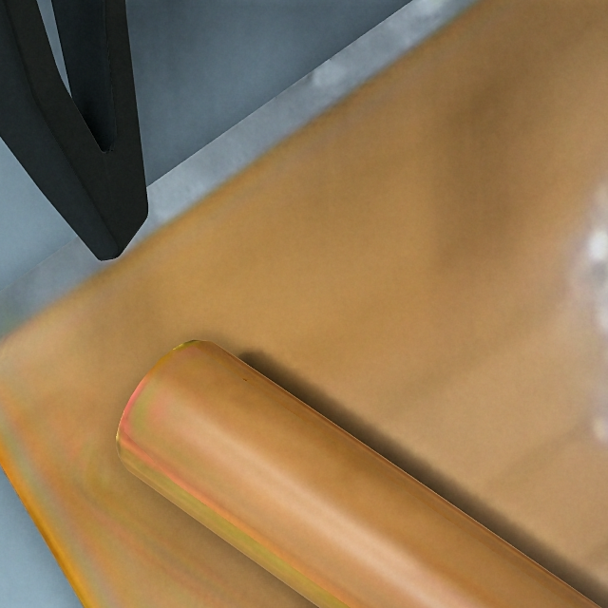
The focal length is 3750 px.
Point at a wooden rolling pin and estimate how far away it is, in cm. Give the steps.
Pixel: (279, 497)
Endpoints: (301, 595), (392, 463)
Size in pixels = √((392 - 301)² + (595 - 463)²) = 160 px
True size ≈ 2.7 cm
Distance = focal length · true size / size in pixels = 3750 · 2.7 / 160 = 63.3 cm
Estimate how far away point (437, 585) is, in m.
0.607
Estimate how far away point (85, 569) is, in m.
0.658
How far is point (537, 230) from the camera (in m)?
0.648
